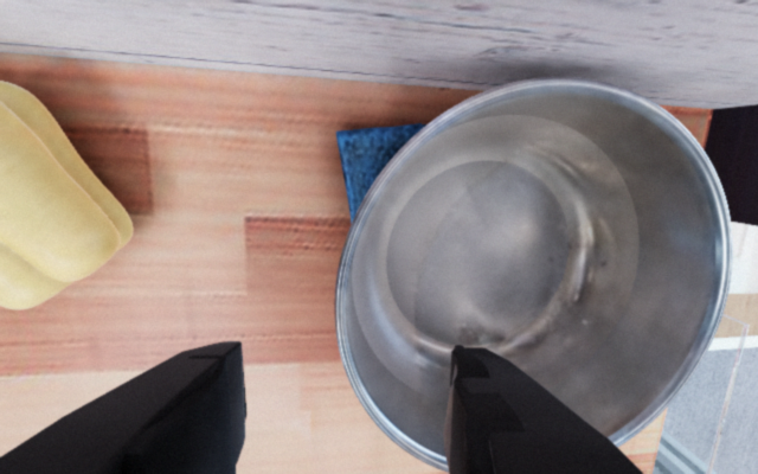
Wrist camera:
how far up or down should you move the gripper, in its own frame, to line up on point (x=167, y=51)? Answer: 7.7 centimeters up
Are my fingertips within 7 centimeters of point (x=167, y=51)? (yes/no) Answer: no
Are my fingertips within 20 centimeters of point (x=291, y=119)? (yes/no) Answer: yes
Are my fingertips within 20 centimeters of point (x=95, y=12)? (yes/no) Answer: yes
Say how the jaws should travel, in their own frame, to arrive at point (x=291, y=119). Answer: 2.4 centimeters left; 6.1 centimeters up; 7.2 centimeters forward
